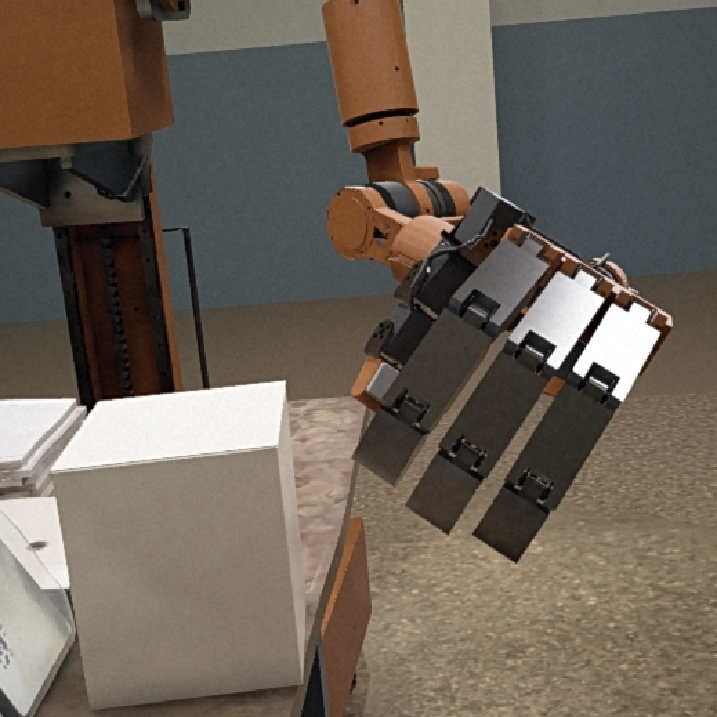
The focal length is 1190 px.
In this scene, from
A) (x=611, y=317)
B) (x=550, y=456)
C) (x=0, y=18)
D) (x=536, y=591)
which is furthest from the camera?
(x=536, y=591)

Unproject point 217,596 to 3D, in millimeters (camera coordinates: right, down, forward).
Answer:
(-77, 130, 656)

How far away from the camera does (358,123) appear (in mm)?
1225

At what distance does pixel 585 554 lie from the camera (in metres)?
2.333

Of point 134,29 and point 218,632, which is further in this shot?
point 134,29

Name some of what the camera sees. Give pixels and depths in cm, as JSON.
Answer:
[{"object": "white slab", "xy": [28, 424], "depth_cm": 98.5}, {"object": "white carton", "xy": [173, 485], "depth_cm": 63.5}]

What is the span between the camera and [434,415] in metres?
0.642

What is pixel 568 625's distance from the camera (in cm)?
208.4

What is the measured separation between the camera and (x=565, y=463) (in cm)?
63.4

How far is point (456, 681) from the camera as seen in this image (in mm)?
1947

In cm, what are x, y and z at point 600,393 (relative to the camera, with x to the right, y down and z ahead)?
(13.1, 1.9, 64.6)

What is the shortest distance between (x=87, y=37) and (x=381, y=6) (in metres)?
0.330

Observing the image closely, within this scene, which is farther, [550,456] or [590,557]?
[590,557]

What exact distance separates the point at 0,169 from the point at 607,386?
1002 millimetres

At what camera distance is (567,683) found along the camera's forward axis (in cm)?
191.4

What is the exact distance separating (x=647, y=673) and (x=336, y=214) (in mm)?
1086

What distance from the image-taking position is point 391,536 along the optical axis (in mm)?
2497

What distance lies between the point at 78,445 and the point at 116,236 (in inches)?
39.68
